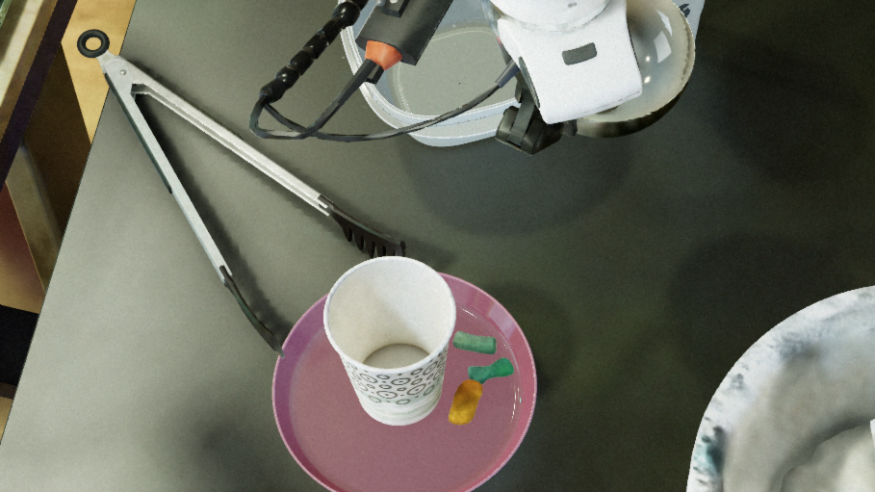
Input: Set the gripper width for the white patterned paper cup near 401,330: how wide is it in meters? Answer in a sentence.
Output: For the white patterned paper cup near 401,330, the width is 0.09 m.
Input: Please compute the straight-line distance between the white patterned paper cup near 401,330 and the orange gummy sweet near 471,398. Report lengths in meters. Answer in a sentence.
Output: The actual distance between the white patterned paper cup near 401,330 and the orange gummy sweet near 471,398 is close to 0.07 m.
